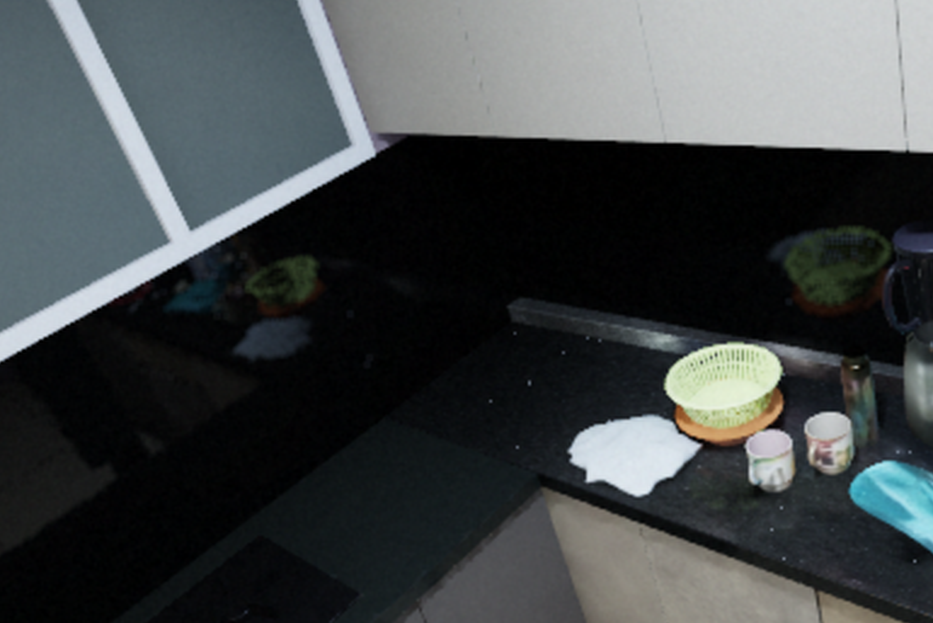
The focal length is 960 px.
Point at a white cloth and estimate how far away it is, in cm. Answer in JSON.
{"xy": [631, 469], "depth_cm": 210.1}
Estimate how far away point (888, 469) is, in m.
1.93
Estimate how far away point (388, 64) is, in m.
2.25
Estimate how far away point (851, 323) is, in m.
2.16
